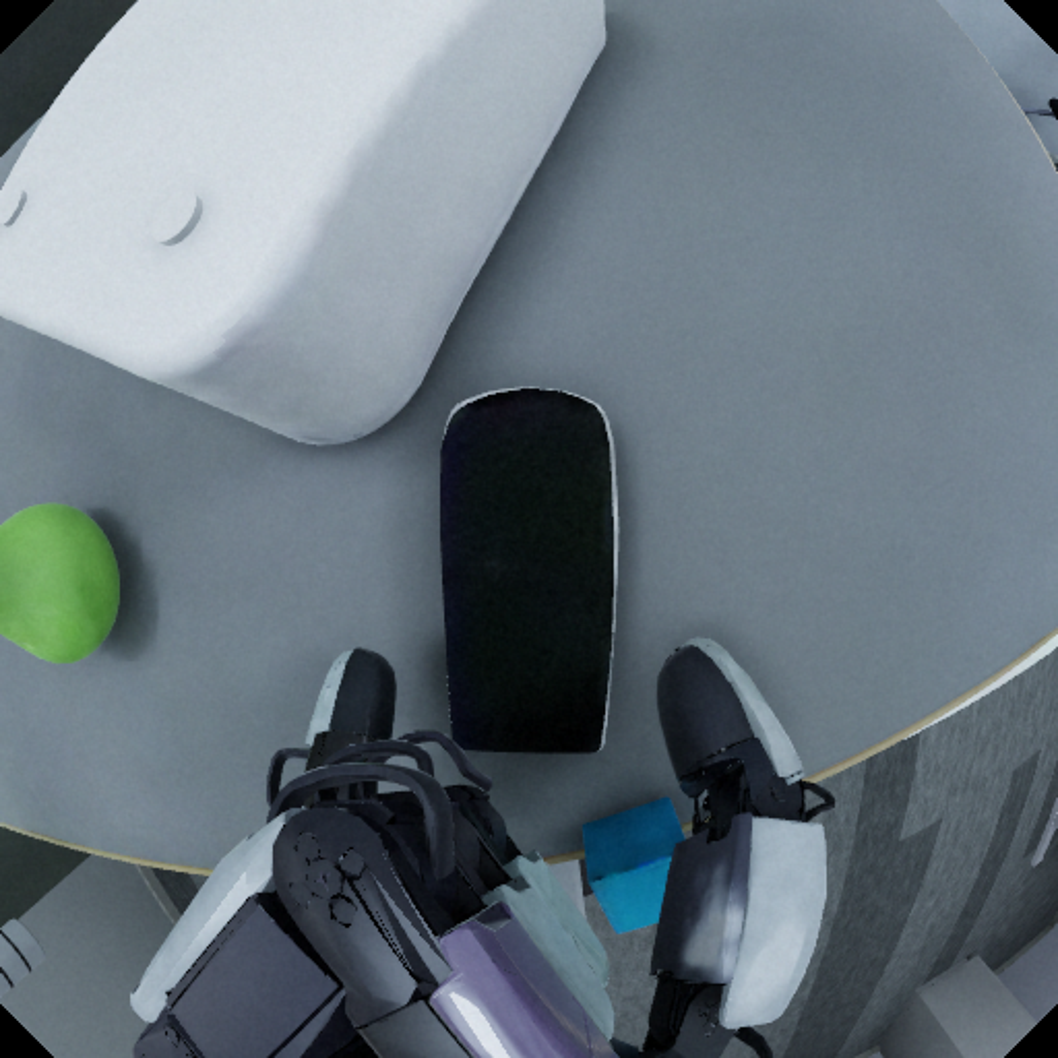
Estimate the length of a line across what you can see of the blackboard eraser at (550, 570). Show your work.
Physical size ≈ 5.3 cm
Endpoints: (442, 570), (617, 570)
Apparent size = 617 - 442 = 175 px
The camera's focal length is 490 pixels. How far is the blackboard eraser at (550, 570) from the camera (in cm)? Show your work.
Depth = focal length × physical size / apparent size = 490 × 5.3 / 175 = 14.8 cm
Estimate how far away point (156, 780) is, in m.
0.187
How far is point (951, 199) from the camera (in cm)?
15.8
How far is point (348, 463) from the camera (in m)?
0.173
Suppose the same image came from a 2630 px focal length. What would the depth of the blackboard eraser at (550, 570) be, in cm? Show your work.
Depth = focal length × physical size / apparent size = 2630 × 5.3 / 175 = 79.7 cm
